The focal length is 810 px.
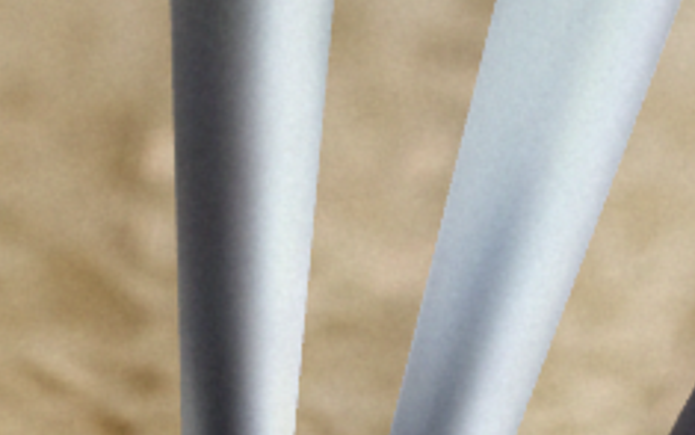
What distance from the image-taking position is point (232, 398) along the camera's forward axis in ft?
0.231

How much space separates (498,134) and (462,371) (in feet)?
0.074

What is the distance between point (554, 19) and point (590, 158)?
0.42 inches

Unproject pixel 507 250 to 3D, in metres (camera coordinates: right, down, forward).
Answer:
(0.012, 0.002, 0.065)

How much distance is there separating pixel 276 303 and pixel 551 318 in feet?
0.074

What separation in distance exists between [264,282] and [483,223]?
0.057ft

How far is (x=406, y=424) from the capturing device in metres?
0.081

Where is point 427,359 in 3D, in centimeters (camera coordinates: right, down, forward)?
(0.7, 1.3, 7.5)

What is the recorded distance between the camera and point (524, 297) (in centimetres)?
6.7

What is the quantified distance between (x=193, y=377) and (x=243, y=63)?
32 mm

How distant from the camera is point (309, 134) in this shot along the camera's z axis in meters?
0.058

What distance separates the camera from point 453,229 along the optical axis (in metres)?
0.068

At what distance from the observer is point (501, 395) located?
7.4cm

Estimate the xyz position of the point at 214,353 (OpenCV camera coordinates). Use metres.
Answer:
(-0.011, 0.011, 0.068)

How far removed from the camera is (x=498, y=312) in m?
0.068

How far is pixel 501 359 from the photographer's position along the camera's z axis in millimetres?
71

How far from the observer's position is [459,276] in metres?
0.068
